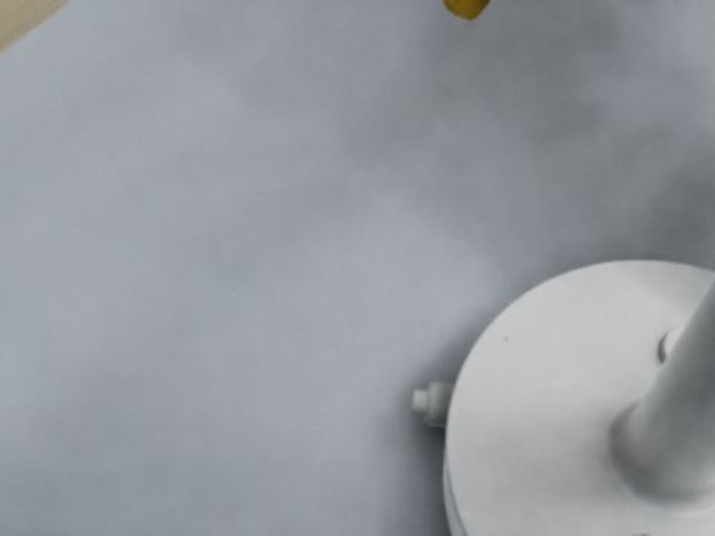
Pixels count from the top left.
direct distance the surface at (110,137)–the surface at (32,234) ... 4 cm.
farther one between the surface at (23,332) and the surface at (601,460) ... The surface at (23,332).
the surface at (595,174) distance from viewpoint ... 27 cm.
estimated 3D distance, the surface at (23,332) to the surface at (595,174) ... 18 cm.
